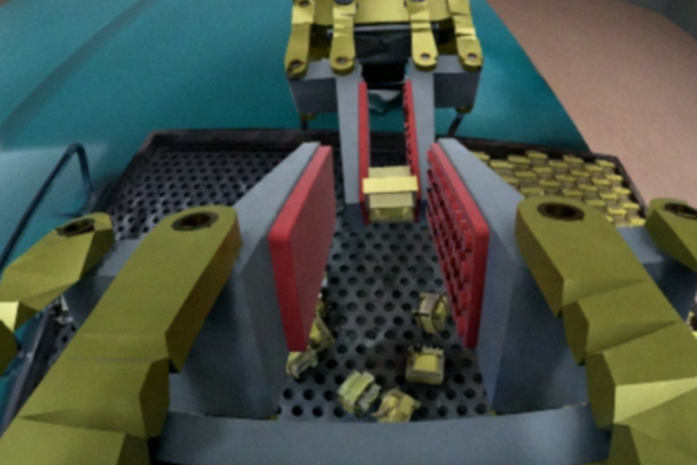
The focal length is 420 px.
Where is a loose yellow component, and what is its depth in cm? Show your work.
Pixel: (381, 197)
Edges: (389, 167), (392, 221)
Size in pixels = √((392 − 389)² + (221 − 167)²) = 54 px
Actual size ≈ 1.8 cm
Depth = focal length × actual size ÷ size in pixels = 420 × 1.8 ÷ 54 = 14.0 cm
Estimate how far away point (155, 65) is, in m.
0.421
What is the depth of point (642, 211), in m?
0.286
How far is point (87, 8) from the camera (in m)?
0.616
